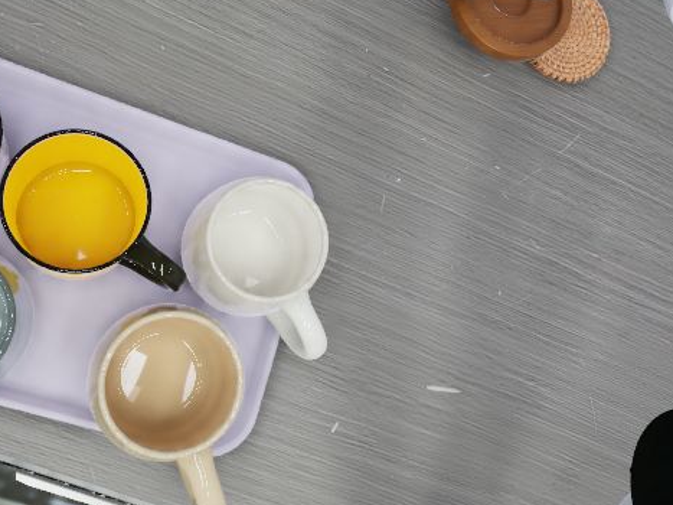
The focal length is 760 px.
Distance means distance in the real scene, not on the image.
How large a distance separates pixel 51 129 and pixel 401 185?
0.268m

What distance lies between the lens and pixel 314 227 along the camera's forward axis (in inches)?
20.30

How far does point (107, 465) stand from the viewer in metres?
0.516

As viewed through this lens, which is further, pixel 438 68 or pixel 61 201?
pixel 438 68

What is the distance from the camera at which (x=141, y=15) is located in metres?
0.553

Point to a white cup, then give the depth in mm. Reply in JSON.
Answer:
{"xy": [273, 244], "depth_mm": 559}

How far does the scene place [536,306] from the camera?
63.7 centimetres

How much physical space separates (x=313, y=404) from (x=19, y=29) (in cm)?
34.3

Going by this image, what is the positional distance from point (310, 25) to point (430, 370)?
0.288 meters

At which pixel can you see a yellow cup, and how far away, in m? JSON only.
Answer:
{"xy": [88, 220], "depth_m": 0.517}

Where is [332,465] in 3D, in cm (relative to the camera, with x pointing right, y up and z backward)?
(-0.3, -15.6, -56.7)

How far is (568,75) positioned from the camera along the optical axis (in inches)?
26.12

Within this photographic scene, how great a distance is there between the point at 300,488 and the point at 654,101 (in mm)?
466

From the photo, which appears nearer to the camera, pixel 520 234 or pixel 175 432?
pixel 175 432

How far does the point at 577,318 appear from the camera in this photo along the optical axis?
64.8cm

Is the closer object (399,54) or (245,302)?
(245,302)

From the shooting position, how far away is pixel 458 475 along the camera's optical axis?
599 millimetres

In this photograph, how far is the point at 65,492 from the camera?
50.7 centimetres

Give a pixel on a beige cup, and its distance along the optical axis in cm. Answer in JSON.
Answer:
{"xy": [136, 380], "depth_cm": 51.8}

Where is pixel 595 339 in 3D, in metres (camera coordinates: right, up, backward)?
(0.219, -0.073, -0.652)
